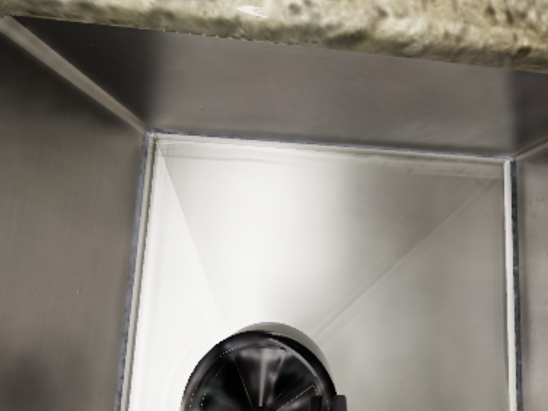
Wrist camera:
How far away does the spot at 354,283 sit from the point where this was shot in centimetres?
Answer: 27.4
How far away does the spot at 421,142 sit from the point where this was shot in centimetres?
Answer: 26.0
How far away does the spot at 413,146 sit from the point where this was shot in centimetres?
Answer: 27.2
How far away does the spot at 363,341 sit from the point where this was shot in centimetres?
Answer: 26.3
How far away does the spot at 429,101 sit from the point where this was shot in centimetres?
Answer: 19.6
